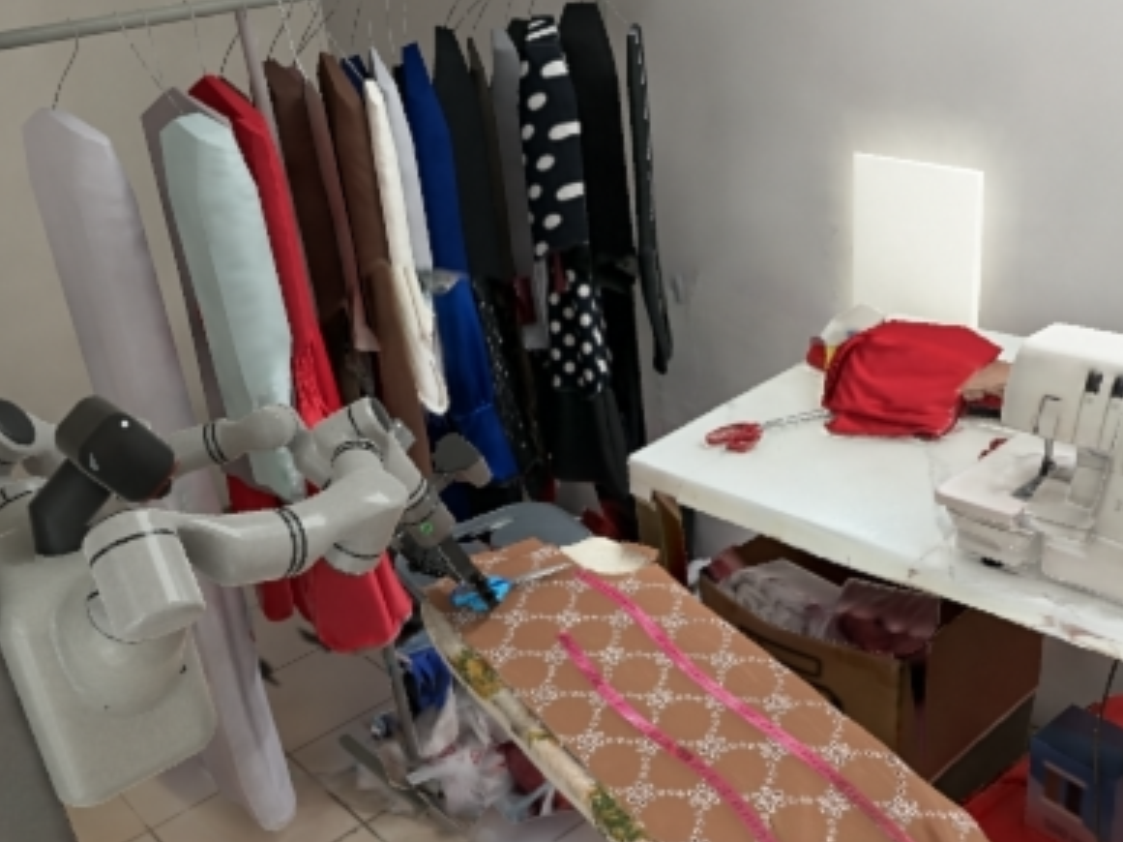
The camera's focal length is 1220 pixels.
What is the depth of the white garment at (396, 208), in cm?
200.7
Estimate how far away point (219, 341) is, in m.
1.885
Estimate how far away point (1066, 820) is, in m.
1.779
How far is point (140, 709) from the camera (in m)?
1.292
